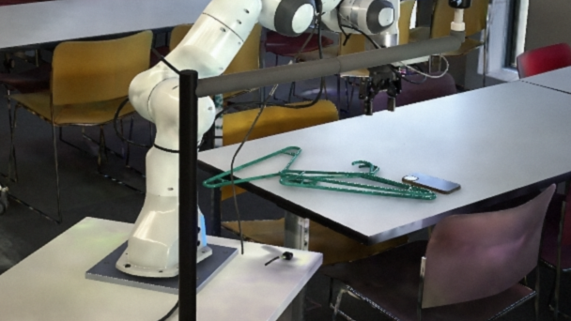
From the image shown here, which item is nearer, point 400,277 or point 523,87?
point 400,277

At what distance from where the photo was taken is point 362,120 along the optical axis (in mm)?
3595

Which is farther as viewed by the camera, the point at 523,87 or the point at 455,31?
the point at 523,87

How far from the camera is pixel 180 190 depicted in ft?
5.936

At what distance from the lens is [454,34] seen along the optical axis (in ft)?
6.928

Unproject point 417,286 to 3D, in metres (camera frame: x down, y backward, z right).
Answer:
(0.359, -3.186, 0.375)

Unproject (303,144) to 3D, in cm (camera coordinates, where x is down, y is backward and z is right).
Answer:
(-4.9, -334.8, 5.5)

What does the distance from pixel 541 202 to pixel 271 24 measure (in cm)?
96.5

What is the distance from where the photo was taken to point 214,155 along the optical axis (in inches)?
127.01

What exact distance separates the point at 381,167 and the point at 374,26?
54.3cm

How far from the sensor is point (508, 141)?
3.434 m

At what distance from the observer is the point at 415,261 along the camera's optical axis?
3300mm

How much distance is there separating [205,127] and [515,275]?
3.654ft

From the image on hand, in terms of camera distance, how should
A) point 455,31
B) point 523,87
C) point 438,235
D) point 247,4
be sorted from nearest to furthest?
point 455,31, point 247,4, point 438,235, point 523,87

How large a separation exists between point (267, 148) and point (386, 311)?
0.623 meters

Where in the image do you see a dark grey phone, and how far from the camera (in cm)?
(430, 185), 300.9 cm

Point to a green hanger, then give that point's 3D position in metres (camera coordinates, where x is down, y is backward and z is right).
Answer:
(371, 175), at (0.042, -3.035, 0.233)

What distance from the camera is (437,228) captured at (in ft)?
9.087

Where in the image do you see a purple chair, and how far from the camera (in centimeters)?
(437,301), 287.5 centimeters

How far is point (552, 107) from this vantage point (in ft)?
12.492
